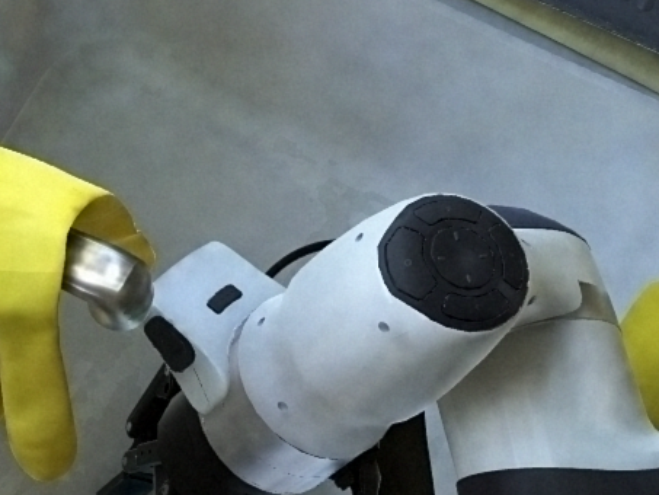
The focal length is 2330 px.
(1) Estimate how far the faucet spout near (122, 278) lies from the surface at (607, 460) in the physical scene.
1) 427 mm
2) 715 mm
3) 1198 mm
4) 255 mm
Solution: 4)
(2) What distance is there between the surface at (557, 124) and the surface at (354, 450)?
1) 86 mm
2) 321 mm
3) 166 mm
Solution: 2)
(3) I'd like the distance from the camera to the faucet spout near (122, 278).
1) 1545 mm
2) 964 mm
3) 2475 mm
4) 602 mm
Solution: 2)
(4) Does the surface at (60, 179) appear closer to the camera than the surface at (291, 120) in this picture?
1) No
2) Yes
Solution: 2)
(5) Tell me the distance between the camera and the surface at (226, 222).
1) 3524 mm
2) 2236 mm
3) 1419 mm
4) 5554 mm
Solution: 3)
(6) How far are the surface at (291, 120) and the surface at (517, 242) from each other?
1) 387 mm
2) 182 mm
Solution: 1)
